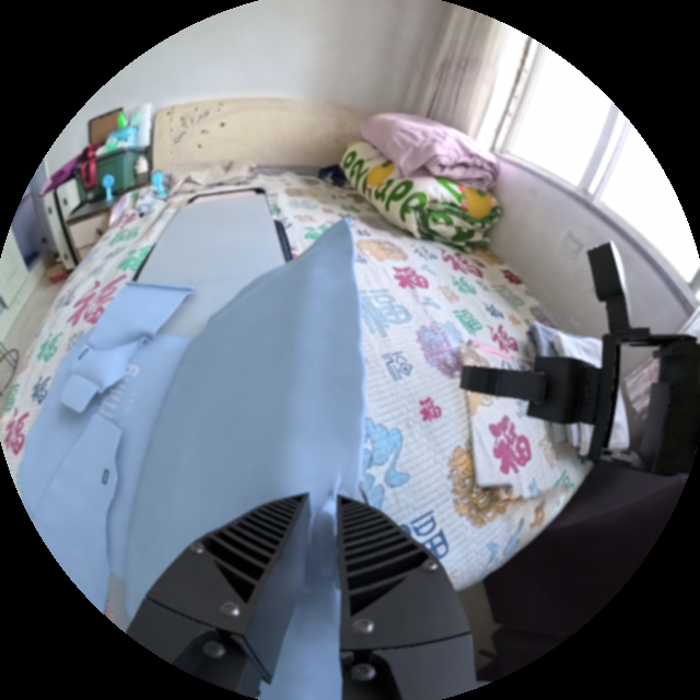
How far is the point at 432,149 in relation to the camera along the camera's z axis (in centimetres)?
70.9

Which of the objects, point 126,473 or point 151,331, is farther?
point 151,331

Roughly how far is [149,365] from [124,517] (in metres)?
0.247

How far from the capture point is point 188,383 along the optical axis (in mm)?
251

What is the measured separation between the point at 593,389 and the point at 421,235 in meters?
0.961

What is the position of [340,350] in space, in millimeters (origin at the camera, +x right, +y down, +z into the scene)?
(-6, 0, 148)

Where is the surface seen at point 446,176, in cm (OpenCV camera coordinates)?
(40.5, -72.5, 81.2)

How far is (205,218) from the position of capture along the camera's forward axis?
0.724 m

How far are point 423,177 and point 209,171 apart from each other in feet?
3.943

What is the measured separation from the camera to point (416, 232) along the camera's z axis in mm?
907

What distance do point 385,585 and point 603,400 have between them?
0.650 ft

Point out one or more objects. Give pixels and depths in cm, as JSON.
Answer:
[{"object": "dark green storage box", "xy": [124, 185], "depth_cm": 82.6}, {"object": "beige crumpled blanket", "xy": [224, 170], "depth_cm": 107.1}, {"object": "pink folded quilt", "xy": [411, 149], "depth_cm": 74.9}]

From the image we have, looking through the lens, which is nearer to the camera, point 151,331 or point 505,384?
point 505,384

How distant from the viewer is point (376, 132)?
918 millimetres

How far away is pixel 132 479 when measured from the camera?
21.3 cm

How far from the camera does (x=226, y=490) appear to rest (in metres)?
0.119

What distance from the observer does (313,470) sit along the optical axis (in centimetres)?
10.3

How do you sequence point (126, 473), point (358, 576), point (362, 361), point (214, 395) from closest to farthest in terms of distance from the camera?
1. point (358, 576)
2. point (362, 361)
3. point (214, 395)
4. point (126, 473)
